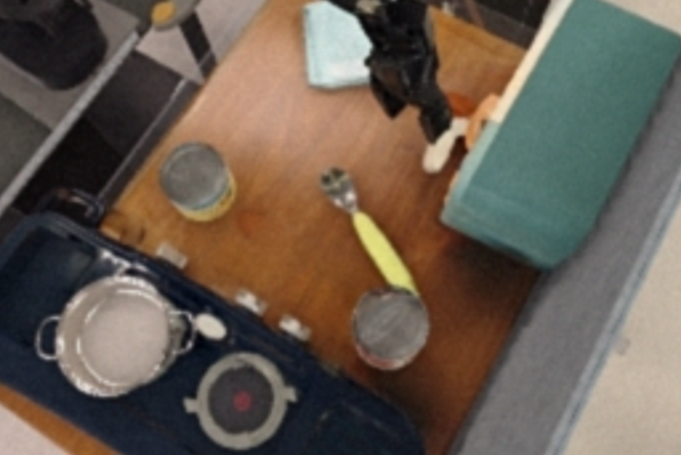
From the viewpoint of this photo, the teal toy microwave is 53.6 cm away.
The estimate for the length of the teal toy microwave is 23.7 cm.
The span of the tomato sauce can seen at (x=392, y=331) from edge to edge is 6.5 cm.
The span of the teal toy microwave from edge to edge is 12.5 cm.
